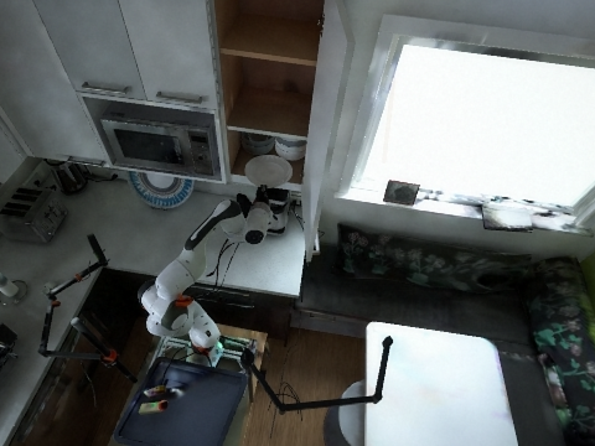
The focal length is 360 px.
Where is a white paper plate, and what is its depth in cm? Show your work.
Location: (274, 166)
Endpoints: (244, 171), (292, 171)
Apparent size = 292 - 244 = 48 px
Real size: about 22.5 cm
Distance = focal length * real size / apparent size = 360 * 22.5 / 48 = 168.8 cm
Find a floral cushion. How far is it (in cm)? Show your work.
Location: (476, 273)
Endpoints: (337, 249), (521, 279)
Apparent size = sqrt((521 - 337)^2 + (279 - 249)^2) = 186 px
Real size: about 121.2 cm
Distance = focal length * real size / apparent size = 360 * 121.2 / 186 = 234.6 cm
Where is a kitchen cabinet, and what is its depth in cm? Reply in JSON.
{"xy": [97, 53], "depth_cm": 129.2}
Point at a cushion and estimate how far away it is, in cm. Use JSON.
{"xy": [563, 358], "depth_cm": 205.4}
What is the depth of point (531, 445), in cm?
191.9
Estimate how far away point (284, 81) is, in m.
1.660
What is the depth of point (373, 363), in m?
1.929
